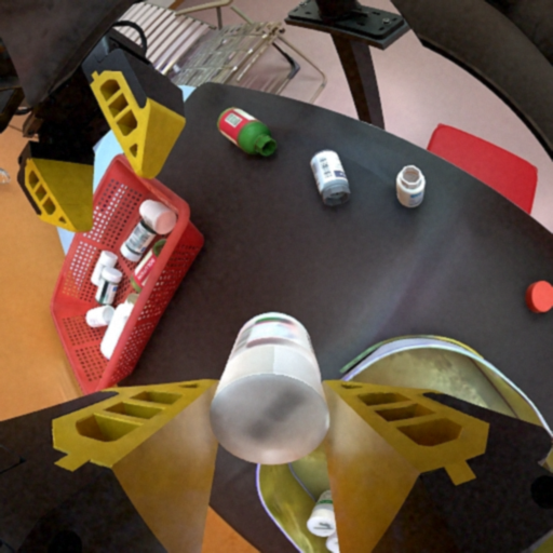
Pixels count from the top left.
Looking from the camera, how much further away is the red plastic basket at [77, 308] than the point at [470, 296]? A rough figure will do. 0.20m.
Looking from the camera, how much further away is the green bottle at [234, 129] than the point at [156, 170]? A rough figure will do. 0.16m.
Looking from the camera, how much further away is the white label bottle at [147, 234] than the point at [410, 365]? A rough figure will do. 0.13m.
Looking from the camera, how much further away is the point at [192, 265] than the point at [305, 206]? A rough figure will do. 0.05m.
